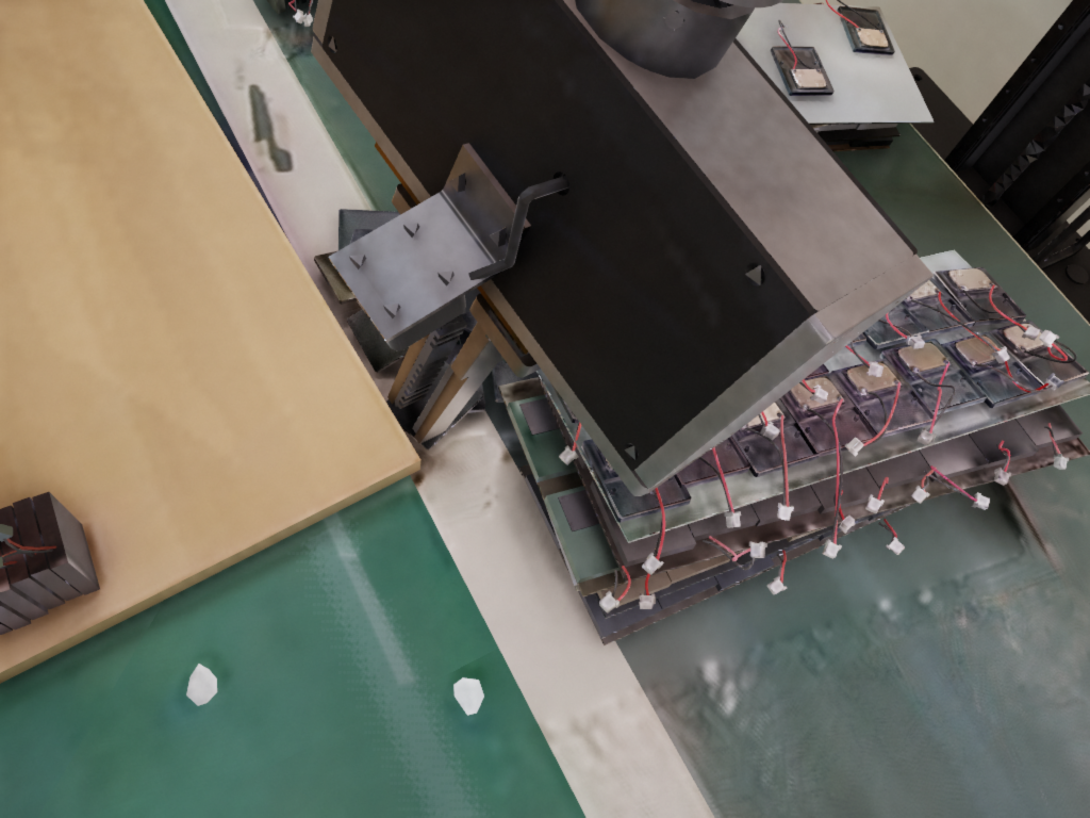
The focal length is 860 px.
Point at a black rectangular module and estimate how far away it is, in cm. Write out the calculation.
Position in the image: (930, 376)
Edge pixels: (896, 347), (947, 412)
Span in pixels = sqrt((947 - 896)^2 + (412 - 347)^2) = 83 px
Actual span ≈ 3.1 cm
Depth = focal length * actual span / span in pixels = 860 * 3.1 / 83 = 32.1 cm
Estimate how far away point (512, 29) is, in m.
0.188
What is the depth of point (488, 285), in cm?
23.1
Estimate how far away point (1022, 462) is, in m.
0.327
